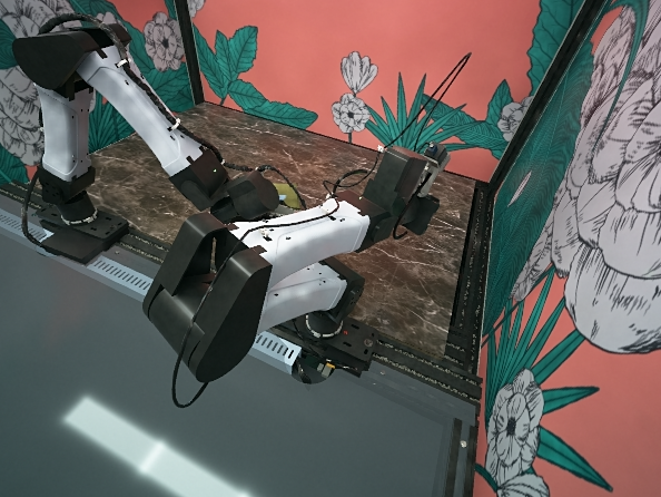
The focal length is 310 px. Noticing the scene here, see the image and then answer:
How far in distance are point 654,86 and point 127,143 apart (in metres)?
1.235

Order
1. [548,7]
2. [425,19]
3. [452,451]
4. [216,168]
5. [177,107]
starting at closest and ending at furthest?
[452,451]
[216,168]
[548,7]
[425,19]
[177,107]

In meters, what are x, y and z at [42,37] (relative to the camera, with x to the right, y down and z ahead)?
(-0.371, -0.271, 0.401)

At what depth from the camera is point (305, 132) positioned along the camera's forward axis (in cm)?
119.8

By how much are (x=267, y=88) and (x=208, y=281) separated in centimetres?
106.6

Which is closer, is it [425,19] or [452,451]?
[452,451]

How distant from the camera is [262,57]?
1102 millimetres

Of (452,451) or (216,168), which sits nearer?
(452,451)

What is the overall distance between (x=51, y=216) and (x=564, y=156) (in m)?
1.072

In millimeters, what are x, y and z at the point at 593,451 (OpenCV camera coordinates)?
(225, 174, 272)

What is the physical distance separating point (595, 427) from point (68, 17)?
787 mm

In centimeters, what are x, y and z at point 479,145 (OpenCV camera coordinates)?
(46.4, -32.2, 99.9)

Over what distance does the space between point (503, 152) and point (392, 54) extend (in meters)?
0.449

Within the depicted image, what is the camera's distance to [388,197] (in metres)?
0.450

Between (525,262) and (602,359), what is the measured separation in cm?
30.6

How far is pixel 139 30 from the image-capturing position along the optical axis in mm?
996

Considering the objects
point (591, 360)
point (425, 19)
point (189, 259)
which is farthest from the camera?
point (425, 19)

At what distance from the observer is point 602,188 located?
0.421 metres

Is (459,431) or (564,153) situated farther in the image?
(564,153)

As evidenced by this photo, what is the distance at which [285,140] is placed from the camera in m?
1.132

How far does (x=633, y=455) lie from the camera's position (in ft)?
0.774

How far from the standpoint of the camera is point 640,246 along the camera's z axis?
0.313m

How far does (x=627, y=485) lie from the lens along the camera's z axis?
232 millimetres
